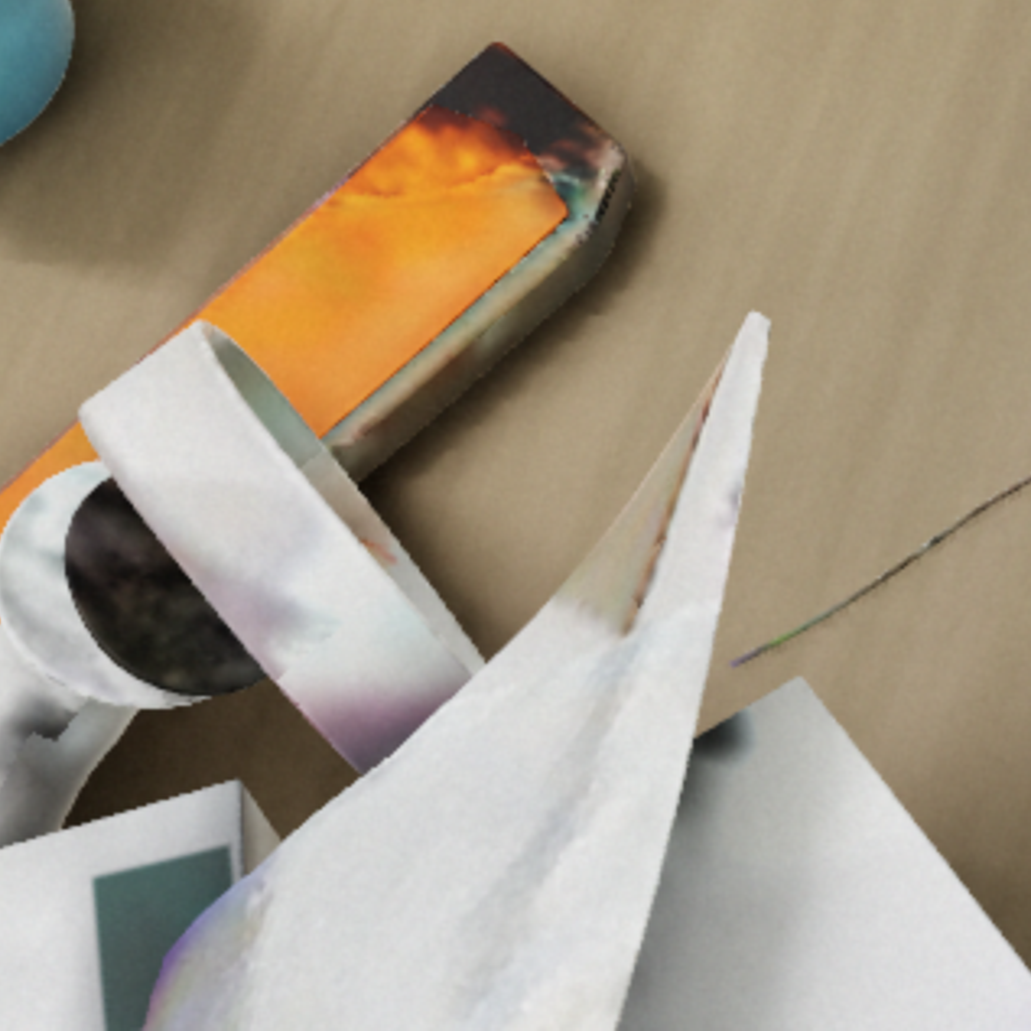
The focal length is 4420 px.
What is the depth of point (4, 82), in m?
0.94
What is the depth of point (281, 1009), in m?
0.77
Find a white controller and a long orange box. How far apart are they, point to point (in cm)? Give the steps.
White controller: at (255, 557), depth ≈ 81.2 cm
Long orange box: at (424, 326), depth ≈ 91.6 cm
Difference across the image ≈ 4.1 cm
Depth difference = 91.6 − 81.2 = 10.4 cm
Distance = √(difference across the image² + depth difference²) = √(4.1² + 10.4²) = 11.2 cm
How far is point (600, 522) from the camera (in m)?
0.91
